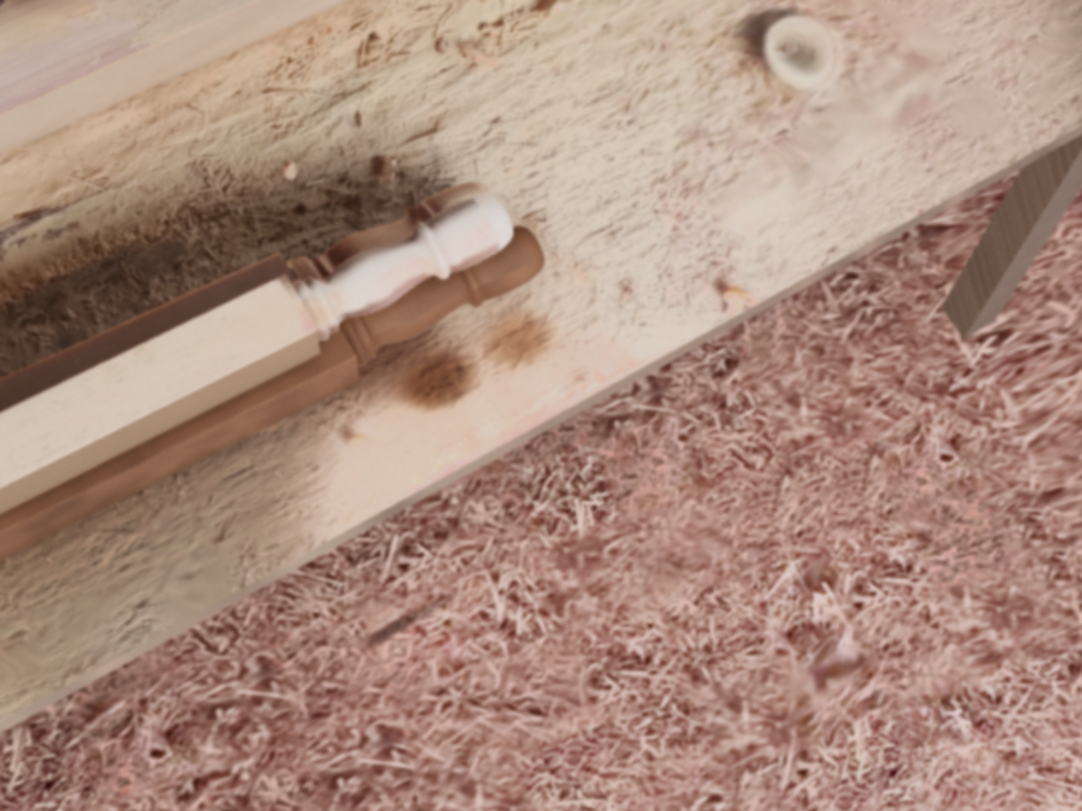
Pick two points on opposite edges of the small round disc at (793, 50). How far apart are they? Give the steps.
Actual size ≈ 10.2 cm
Endpoints: (744, 50), (833, 50)
Size in pixels = 833 − 744 = 89 px
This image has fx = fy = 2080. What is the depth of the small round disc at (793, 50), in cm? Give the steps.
Depth = focal length × actual size / size in pixels = 2080 × 10.2 / 89 = 238.4 cm
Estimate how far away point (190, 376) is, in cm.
193.9
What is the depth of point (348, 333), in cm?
206.1
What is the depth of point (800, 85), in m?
2.323
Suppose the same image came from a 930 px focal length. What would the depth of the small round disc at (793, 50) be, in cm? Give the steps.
Depth = focal length × actual size / size in pixels = 930 × 10.2 / 89 = 106.6 cm
